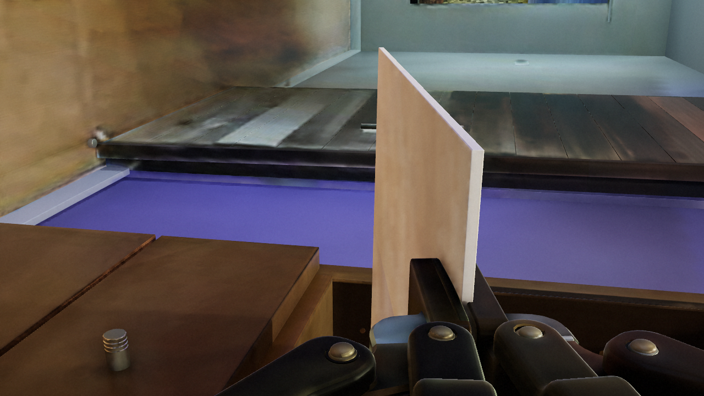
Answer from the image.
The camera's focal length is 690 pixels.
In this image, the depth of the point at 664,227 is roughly 69 inches.
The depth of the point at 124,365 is 13 inches.
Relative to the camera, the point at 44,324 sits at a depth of 15 inches.
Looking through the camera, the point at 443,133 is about 6 inches away.
